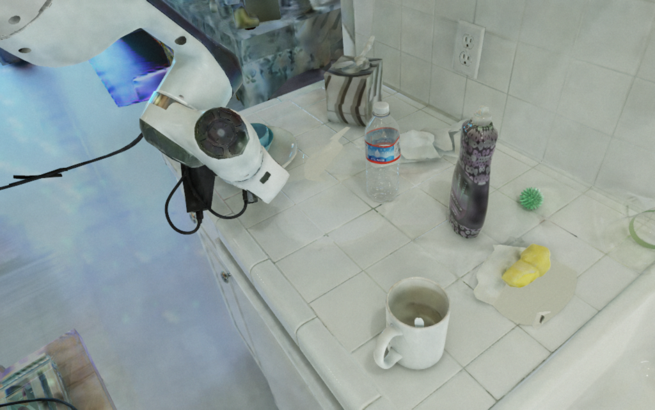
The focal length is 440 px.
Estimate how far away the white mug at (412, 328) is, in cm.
60.4
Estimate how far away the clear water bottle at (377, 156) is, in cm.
81.9
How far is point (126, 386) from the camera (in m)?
1.616
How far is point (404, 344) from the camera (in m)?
0.573
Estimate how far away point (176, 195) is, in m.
2.464
